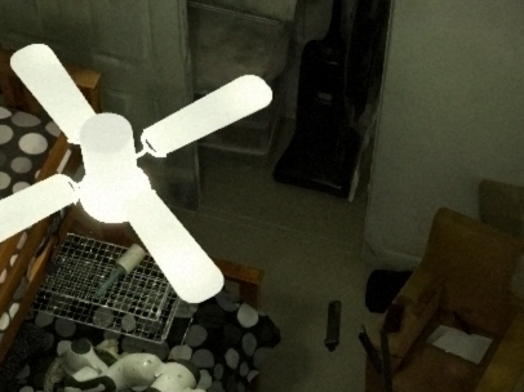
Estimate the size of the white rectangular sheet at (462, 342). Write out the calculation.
Actual size: about 21.8 cm
Edge pixels: (435, 331), (485, 352)
Size in pixels = sqrt((485 - 435)^2 + (352 - 331)^2) = 54 px
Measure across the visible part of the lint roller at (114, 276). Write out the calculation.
Actual size: about 23.4 cm
Edge pixels: (98, 295), (141, 247)
Size in pixels = sqrt((141 - 98)^2 + (295 - 247)^2) = 64 px
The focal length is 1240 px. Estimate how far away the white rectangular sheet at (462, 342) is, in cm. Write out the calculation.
Depth = focal length * actual size / size in pixels = 1240 * 21.8 / 54 = 500.6 cm
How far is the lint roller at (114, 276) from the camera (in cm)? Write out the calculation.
Depth = focal length * actual size / size in pixels = 1240 * 23.4 / 64 = 453.4 cm
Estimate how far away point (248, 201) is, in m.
6.013
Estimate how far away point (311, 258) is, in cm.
582.8
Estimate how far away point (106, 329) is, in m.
4.598
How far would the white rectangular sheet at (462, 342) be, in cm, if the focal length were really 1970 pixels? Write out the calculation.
Depth = focal length * actual size / size in pixels = 1970 * 21.8 / 54 = 795.3 cm
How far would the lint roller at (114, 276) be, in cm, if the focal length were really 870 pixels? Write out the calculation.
Depth = focal length * actual size / size in pixels = 870 * 23.4 / 64 = 318.1 cm
